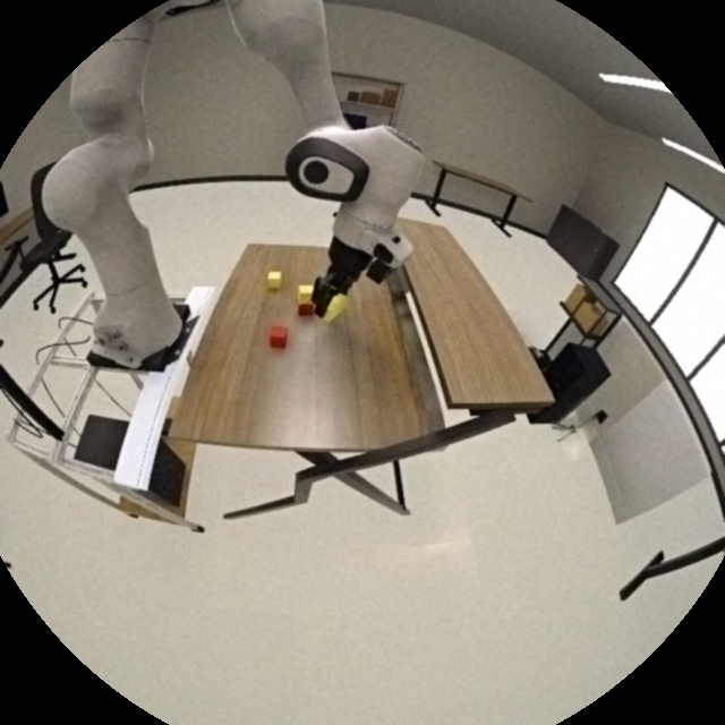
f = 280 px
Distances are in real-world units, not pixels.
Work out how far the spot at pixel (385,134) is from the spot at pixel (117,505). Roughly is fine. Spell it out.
one hundred twenty-four centimetres
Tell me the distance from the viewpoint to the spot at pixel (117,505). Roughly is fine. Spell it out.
sixty-three centimetres
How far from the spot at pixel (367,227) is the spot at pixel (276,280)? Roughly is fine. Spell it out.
thirty-three centimetres
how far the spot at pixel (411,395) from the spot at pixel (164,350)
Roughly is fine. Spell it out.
forty-seven centimetres
